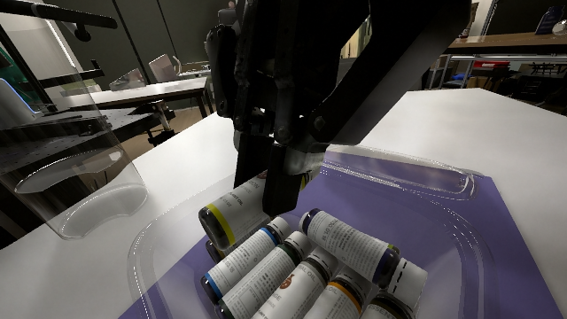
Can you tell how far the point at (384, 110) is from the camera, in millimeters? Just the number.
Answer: 74
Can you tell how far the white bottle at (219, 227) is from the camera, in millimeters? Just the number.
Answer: 85
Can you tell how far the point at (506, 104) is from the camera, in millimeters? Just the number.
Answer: 435
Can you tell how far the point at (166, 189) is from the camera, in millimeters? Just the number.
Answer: 281
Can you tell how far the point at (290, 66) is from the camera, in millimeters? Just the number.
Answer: 74
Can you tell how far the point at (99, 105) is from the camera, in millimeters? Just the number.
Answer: 1232
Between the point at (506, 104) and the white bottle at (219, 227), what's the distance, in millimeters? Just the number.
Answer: 662
